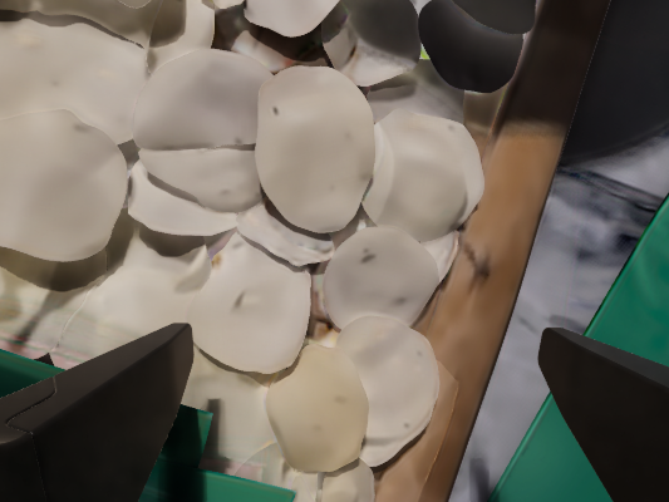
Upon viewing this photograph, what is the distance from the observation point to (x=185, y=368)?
0.337 feet

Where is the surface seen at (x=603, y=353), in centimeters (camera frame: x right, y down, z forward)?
(5.5, 2.1, 9.0)

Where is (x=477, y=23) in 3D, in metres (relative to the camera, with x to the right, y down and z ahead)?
(0.055, -0.088, 0.169)

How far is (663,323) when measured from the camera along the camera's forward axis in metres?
0.184

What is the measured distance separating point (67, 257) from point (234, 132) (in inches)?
2.46

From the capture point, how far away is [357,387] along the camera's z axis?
0.149 m

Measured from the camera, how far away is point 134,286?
0.142 m

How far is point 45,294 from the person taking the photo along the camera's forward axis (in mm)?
133

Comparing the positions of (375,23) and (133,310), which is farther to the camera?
(375,23)

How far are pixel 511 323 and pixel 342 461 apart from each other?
0.090 metres

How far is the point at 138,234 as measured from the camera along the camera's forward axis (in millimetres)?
144

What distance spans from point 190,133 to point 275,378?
0.086 m

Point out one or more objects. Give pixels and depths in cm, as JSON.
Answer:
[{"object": "thin off-white disc", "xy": [329, 149], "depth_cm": 14.9}]

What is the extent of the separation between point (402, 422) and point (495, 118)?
12.3cm

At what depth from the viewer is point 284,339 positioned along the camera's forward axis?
14.9cm

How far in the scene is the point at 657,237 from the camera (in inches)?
7.34

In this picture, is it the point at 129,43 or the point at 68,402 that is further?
the point at 129,43

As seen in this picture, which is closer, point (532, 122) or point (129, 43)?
point (129, 43)
